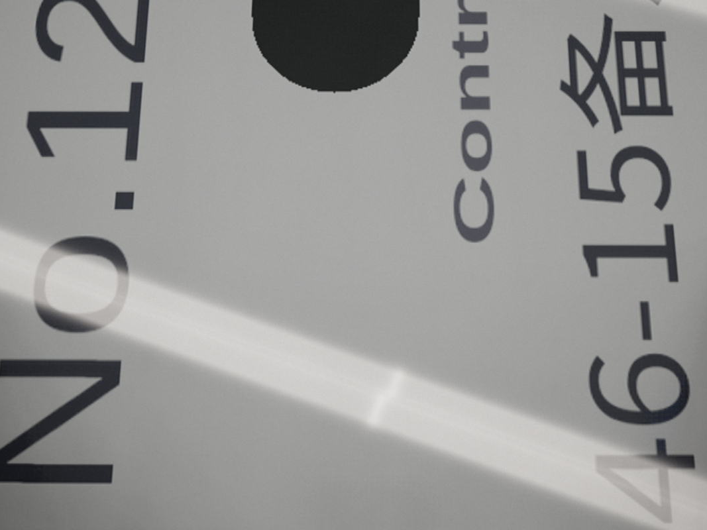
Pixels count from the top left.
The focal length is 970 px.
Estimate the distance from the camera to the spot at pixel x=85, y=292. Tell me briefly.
Estimated at 0.095 m.
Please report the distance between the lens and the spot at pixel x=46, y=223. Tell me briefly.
0.097 m.
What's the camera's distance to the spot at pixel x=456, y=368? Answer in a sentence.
I'd say 0.092 m.
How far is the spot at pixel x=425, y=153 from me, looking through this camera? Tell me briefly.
About 0.098 m.
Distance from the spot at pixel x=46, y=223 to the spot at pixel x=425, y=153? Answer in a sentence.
I get 0.039 m.
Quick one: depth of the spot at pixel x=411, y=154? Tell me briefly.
Depth: 0.098 m.
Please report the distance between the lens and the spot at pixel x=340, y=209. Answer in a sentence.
The depth is 0.097 m.
